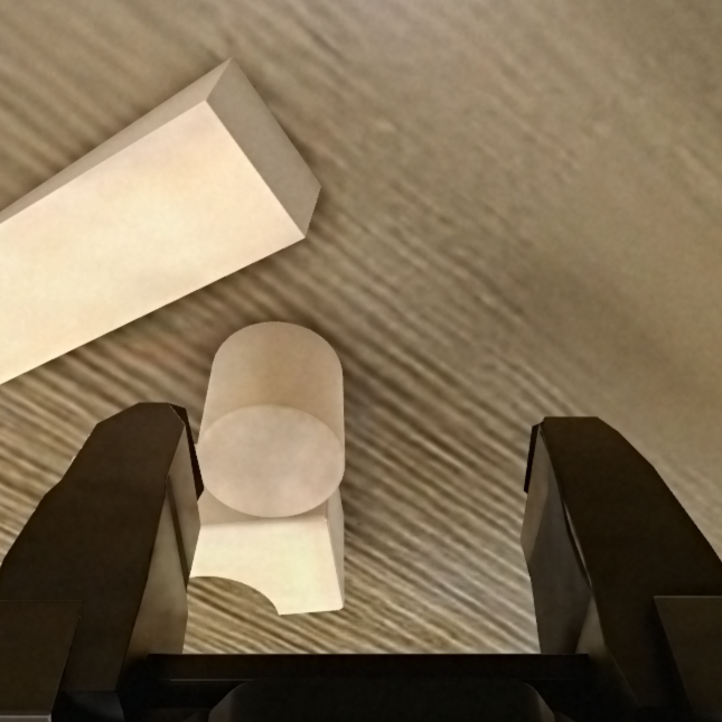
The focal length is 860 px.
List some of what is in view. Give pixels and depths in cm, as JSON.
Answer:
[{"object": "short natural wood cylinder", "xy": [294, 416], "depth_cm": 15.9}, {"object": "natural wood block", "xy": [8, 311], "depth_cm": 17.1}]

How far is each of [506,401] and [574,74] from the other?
2.91 inches

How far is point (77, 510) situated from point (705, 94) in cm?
12.9

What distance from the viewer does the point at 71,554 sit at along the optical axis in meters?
0.099

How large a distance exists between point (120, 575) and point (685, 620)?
0.062 metres

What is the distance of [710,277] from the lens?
179mm

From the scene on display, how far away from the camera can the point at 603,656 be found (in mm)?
93

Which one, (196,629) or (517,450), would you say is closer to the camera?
(517,450)

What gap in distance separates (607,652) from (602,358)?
107 mm

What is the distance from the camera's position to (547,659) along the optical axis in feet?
0.322

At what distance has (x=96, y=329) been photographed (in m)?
0.171

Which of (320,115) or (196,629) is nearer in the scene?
(320,115)

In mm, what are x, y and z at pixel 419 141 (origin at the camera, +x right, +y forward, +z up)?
(11, 161, 41)

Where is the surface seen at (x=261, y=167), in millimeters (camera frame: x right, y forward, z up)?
(-17, 145, 33)

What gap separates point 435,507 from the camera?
0.706 feet

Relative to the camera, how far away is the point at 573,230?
0.564 feet

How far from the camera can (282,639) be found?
0.801 ft

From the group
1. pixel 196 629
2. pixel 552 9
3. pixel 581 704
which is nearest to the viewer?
pixel 581 704
